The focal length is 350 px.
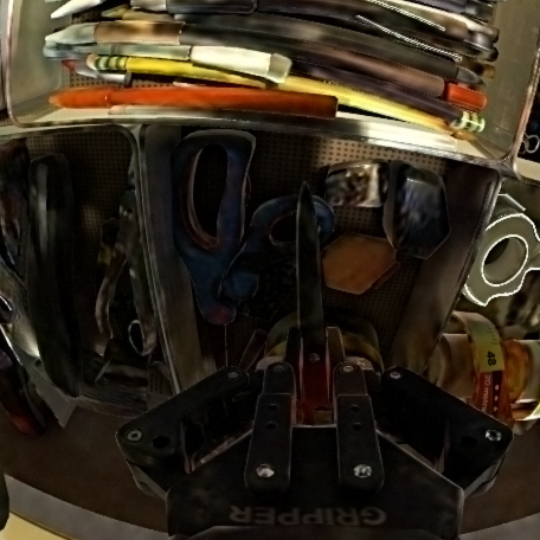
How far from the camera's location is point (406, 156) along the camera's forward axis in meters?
0.163

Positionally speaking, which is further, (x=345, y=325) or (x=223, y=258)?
(x=345, y=325)

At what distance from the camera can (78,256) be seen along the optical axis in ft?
0.732

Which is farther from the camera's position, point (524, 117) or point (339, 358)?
point (339, 358)

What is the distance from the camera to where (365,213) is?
0.185 m

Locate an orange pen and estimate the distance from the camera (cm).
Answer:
[302, 102], 11.0 cm

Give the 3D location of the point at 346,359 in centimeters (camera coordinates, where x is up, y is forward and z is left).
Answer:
(-4.1, 14.9, -3.4)

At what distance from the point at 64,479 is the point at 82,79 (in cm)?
33.2

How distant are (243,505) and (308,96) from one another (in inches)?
5.04

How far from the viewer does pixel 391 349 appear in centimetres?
24.3

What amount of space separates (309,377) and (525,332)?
19.4 cm

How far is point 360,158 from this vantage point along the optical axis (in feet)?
0.548

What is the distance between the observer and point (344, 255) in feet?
0.644

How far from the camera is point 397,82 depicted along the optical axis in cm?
11.3

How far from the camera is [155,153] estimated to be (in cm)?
14.1

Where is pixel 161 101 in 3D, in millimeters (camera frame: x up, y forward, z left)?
(68, 126, 46)

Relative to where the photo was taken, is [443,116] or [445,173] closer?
[443,116]

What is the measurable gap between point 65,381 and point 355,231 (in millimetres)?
226

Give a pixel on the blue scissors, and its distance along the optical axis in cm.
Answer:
[218,313], 20.6 cm
